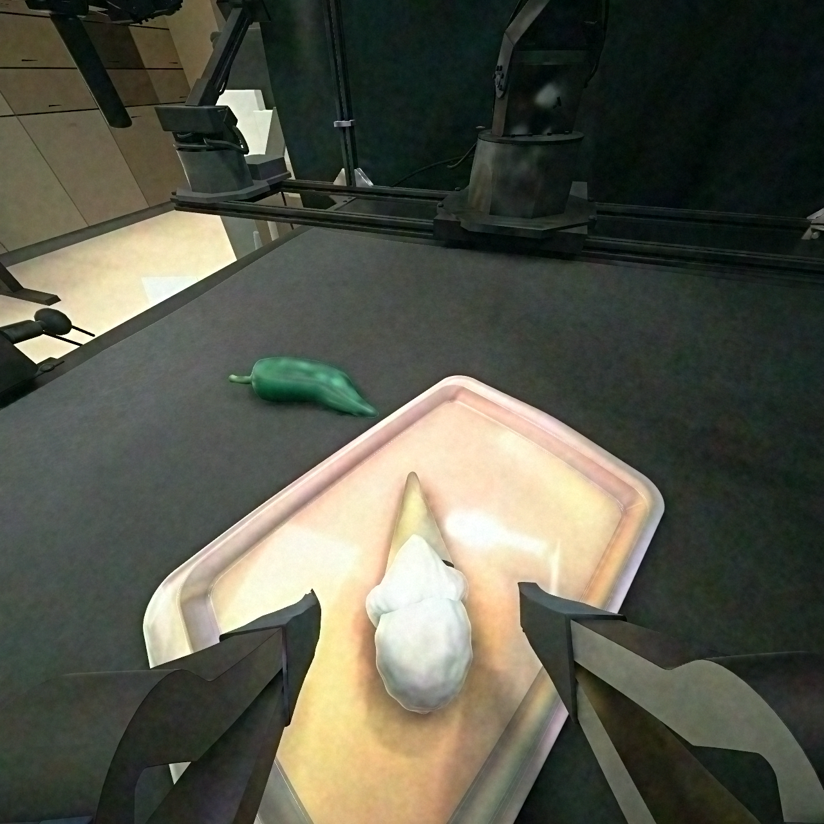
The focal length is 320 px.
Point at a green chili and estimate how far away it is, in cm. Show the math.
Pixel: (336, 384)
Endpoints: (302, 401), (309, 359)
Span in pixels = sqrt((309 - 302)**2 + (401 - 359)**2) = 43 px
Real span ~ 3.0 cm
Distance = focal length * real span / span in pixels = 320 * 3.0 / 43 = 22.3 cm
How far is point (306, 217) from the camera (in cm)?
51.6
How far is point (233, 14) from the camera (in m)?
0.550
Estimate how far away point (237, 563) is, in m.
0.158
